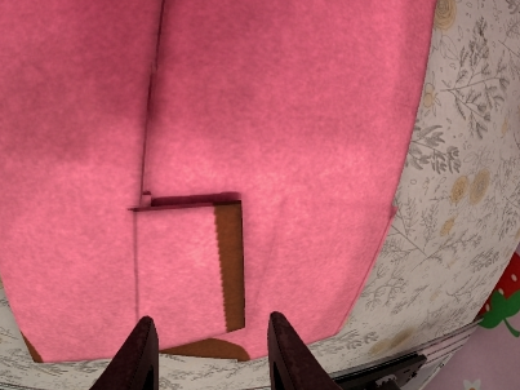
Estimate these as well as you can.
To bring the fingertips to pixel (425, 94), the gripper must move six inches right, two inches up and five inches forward.
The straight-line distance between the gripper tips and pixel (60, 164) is four inches.
